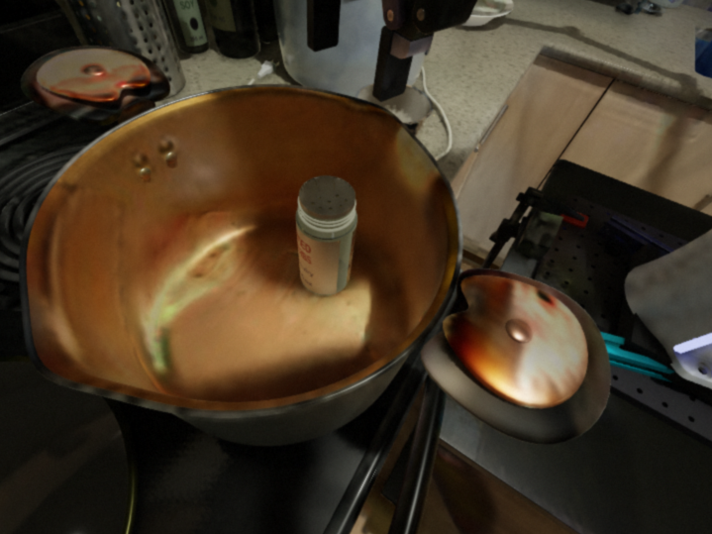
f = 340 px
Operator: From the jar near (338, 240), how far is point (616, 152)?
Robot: 1020 millimeters
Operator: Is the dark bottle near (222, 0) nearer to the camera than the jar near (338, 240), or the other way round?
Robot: the jar
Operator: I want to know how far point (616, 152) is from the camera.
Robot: 918 millimeters
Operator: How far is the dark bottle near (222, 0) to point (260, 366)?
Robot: 620 millimeters
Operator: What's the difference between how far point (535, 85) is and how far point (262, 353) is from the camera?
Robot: 637 millimeters
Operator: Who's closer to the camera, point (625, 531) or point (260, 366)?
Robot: point (260, 366)
